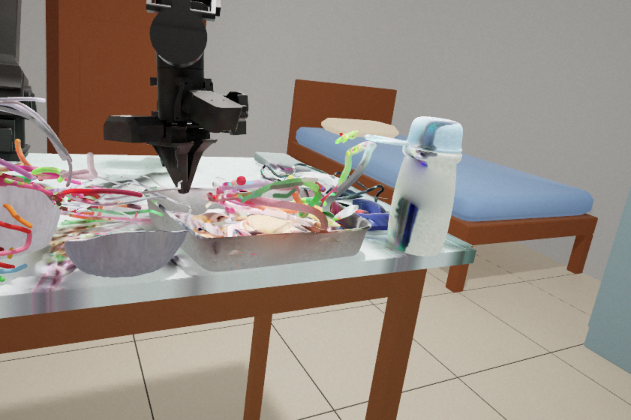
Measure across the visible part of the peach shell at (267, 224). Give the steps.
Physical size ≈ 6.1 cm
Edges: (246, 220), (293, 229)
Apparent size = √((293 - 246)² + (229 - 220)²) = 48 px
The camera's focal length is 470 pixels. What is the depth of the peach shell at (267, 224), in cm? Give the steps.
Depth = focal length · physical size / apparent size = 470 · 6.1 / 48 = 59.7 cm
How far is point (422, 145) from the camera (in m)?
0.599
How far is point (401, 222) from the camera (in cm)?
62.4
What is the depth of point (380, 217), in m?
0.702
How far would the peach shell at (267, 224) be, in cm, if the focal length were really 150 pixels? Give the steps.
Depth = focal length · physical size / apparent size = 150 · 6.1 / 48 = 19.1 cm
